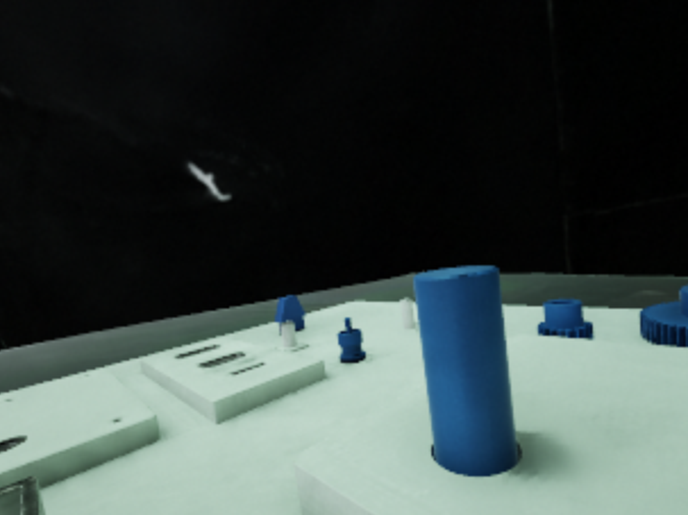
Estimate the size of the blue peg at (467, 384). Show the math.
Real size ≈ 3.7 cm
Edge pixels: (455, 267), (478, 476)
Size in pixels = √((478 - 455)² + (476 - 267)²) = 210 px
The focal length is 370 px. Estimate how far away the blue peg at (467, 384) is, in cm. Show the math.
Distance from the camera = focal length × real size / size in pixels = 370 × 3.7 / 210 = 6.5 cm
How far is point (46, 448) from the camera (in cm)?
11.2
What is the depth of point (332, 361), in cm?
19.0
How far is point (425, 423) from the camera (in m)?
0.09
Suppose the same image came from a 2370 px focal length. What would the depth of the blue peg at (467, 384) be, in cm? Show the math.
Distance from the camera = focal length × real size / size in pixels = 2370 × 3.7 / 210 = 41.8 cm
